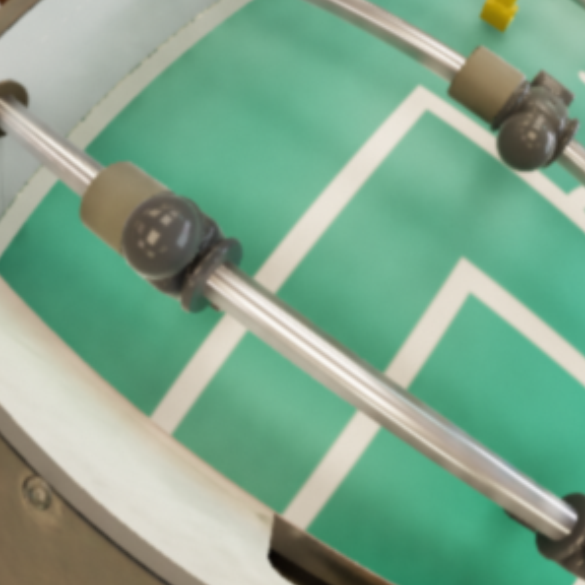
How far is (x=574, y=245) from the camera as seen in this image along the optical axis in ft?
0.793

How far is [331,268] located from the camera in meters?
0.237

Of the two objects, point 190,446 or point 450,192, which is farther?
point 450,192

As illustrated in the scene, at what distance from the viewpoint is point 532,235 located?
0.796ft

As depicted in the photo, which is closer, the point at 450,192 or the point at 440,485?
the point at 440,485

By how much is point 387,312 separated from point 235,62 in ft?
0.644

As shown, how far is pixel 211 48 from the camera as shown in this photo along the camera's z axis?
0.273 metres

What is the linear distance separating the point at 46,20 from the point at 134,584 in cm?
24.1

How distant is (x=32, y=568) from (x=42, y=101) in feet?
0.731

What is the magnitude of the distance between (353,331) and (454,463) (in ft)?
0.339

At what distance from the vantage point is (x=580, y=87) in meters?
0.273

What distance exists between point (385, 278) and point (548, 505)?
0.145 m

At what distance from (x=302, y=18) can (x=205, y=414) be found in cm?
27.7

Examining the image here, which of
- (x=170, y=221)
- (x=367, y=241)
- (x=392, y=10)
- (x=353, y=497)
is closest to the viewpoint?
(x=170, y=221)

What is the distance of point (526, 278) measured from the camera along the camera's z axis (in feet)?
0.776

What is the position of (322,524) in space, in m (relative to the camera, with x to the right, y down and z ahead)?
(0.013, 0.123, 0.207)

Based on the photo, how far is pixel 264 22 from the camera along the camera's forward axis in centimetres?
27.9

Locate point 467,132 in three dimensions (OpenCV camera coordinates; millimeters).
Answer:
(113, -108, 258)

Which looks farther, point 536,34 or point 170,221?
point 536,34

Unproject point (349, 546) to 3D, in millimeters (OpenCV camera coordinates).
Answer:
(28, 136, 204)

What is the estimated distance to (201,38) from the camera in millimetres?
276

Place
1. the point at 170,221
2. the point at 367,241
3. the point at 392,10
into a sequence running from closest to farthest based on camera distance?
the point at 170,221, the point at 367,241, the point at 392,10

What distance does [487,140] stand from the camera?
257 millimetres
